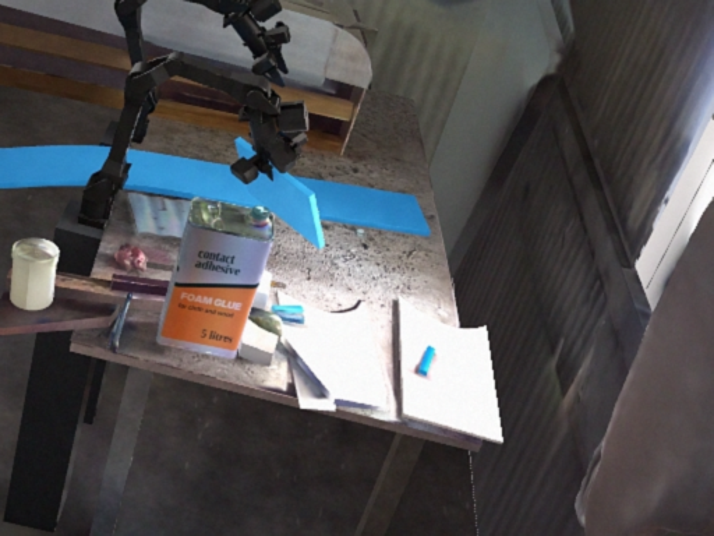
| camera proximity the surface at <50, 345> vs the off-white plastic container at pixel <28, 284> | the off-white plastic container at pixel <28, 284> |
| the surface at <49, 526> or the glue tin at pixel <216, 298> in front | the glue tin at pixel <216, 298> |
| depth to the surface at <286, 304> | 8 feet |
